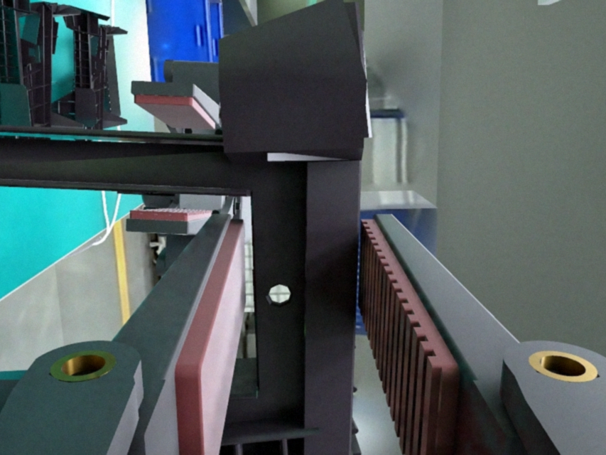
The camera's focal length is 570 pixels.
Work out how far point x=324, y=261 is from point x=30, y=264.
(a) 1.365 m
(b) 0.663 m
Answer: (b) 0.663 m
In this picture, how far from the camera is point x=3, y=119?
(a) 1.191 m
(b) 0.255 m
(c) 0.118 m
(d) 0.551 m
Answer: (d) 0.551 m
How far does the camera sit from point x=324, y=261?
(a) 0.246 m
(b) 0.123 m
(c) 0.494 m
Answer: (b) 0.123 m
